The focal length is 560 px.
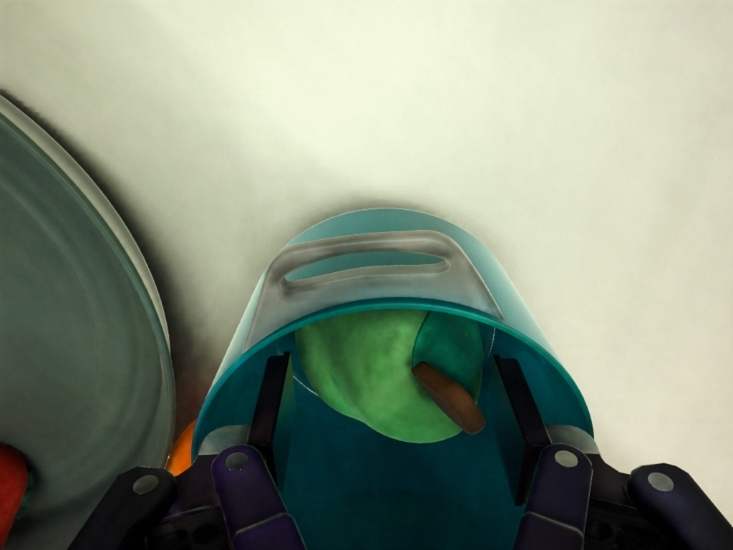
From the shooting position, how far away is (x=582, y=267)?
0.725ft

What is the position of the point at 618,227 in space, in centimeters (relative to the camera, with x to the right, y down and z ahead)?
(9.6, -1.8, 21.3)

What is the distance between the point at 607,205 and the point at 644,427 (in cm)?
11.6

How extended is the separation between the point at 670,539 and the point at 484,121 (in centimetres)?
13.6

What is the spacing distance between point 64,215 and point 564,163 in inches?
7.09

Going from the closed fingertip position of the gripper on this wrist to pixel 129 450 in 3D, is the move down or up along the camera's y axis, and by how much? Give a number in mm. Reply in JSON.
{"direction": "down", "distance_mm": 48}

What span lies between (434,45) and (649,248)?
0.11 m

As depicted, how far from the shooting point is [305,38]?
0.595ft

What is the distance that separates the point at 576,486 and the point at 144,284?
0.14 metres

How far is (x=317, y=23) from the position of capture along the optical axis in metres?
0.18

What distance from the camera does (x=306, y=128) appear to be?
0.20 meters

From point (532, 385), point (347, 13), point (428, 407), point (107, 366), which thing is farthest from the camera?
point (107, 366)

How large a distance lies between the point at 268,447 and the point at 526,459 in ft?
0.20

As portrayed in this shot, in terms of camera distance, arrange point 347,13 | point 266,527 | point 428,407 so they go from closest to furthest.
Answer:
point 266,527
point 428,407
point 347,13

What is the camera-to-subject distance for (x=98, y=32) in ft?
0.59

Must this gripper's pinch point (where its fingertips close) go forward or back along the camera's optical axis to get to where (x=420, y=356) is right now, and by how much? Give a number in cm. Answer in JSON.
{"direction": "back", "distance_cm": 3.1}

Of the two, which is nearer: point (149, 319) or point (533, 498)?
point (533, 498)

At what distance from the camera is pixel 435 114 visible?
0.633 feet

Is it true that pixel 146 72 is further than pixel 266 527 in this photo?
Yes

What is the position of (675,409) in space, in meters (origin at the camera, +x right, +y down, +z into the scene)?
(0.141, 0.061, 0.255)

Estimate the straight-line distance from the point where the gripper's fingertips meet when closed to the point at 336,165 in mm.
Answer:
76

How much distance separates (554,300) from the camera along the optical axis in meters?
0.23

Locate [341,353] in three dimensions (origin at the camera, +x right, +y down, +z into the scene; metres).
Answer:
(-0.007, 0.023, 0.163)

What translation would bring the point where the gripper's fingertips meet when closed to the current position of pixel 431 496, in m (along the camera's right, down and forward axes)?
(0.017, 0.054, 0.037)

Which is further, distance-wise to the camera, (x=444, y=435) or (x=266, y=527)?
(x=444, y=435)

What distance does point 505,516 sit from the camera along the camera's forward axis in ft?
0.62

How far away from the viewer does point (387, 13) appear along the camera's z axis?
0.585ft
